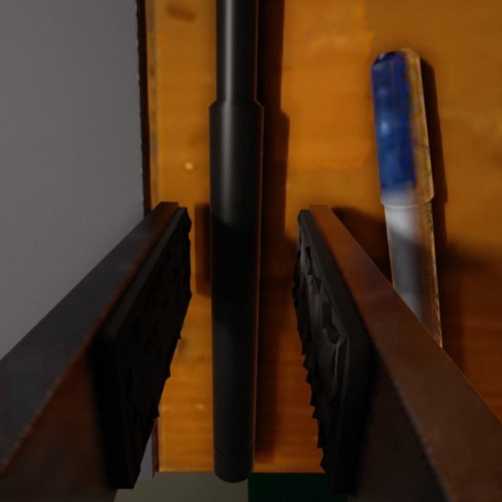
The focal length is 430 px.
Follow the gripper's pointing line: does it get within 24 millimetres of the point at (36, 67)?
nope

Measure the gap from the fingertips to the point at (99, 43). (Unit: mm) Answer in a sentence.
The point at (99, 43) sits 53 millimetres from the gripper's fingertips.

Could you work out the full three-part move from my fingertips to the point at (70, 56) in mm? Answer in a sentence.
Along the gripper's own axes, the point at (70, 56) is offset from the fingertips by 36 millimetres left, 41 millimetres up and 8 millimetres forward.

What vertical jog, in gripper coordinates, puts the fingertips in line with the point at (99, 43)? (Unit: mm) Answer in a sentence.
The TCP, moving up or down in the gripper frame to center on the point at (99, 43), needs to go 43 millimetres up.

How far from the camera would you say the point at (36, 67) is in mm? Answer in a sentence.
The camera is separated from the point at (36, 67) by 89 millimetres.

